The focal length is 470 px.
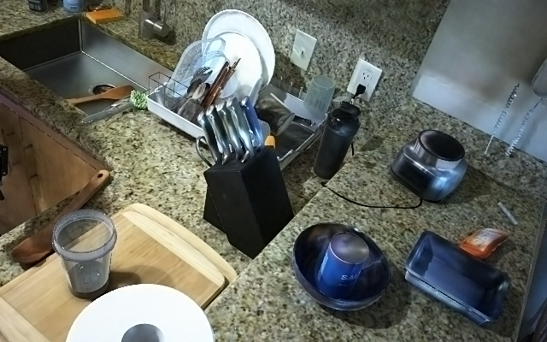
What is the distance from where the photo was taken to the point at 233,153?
3.521 feet

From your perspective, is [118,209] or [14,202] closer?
[118,209]

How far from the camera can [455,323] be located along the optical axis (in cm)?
90.9

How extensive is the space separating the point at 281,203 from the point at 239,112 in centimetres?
23.7

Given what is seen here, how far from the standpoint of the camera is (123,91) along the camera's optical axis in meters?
1.70

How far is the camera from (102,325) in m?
0.46

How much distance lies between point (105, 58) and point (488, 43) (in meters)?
1.34

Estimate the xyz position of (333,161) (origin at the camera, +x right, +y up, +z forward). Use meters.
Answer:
(0.165, 0.027, 1.283)

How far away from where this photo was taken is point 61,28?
5.659 ft

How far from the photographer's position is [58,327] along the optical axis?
0.83 meters

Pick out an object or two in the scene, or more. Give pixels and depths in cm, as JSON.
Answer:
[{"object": "clear plastic cup", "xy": [91, 270], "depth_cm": 81.3}, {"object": "dark rectangular container", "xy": [472, 297], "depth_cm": 96.5}]

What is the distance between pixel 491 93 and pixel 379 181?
38.0 cm

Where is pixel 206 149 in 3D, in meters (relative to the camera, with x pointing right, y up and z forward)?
(-0.190, 0.062, 1.327)

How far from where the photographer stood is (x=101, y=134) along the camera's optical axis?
50.41 inches

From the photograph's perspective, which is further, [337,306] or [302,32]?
[302,32]

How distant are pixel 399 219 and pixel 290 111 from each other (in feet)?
1.39

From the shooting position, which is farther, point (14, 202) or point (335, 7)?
point (14, 202)

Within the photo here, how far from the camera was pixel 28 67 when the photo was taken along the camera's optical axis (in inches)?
66.55
